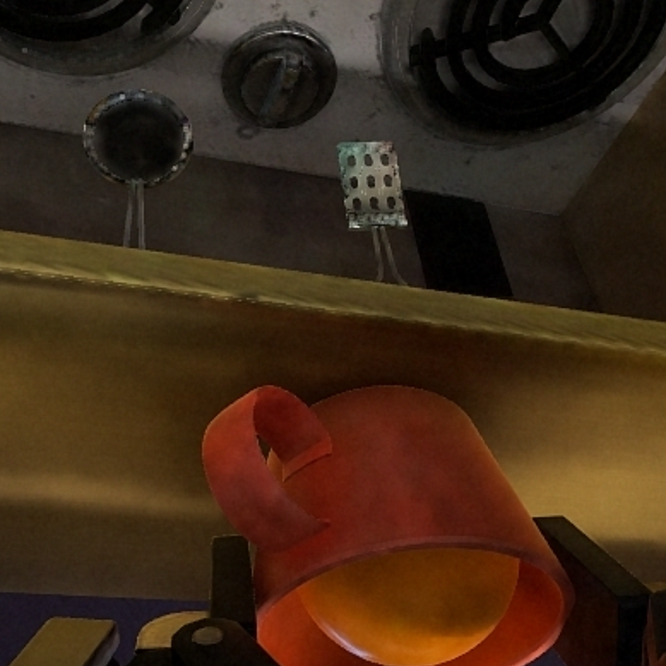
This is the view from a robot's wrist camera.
is the hanging spoon seen at column 142, row 120 on the gripper's right side
Return a boolean. Answer: false
Determine whether the hanging spatula seen at column 362, row 223 is within 0.1 meters of the end-effector fingertips. Return a boolean. Answer: false
Is the hob knob seen at column 288, row 81 less than 0.3 meters from the gripper's fingertips? Return a boolean. Answer: true
The hanging spoon seen at column 142, row 120 is how far from the camera? Answer: 0.32 meters
